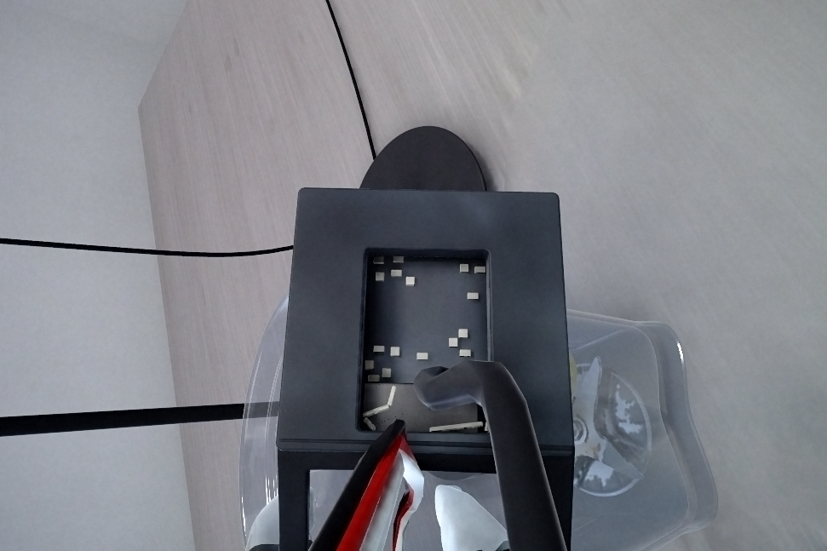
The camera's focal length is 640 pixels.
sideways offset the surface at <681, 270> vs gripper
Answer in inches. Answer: right: 6.2in
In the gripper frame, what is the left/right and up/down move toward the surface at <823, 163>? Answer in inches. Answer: right: 8.2in and up: 4.0in
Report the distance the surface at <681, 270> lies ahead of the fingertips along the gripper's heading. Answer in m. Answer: around 0.181m
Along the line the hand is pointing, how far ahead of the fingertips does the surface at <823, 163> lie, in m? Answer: around 0.138m
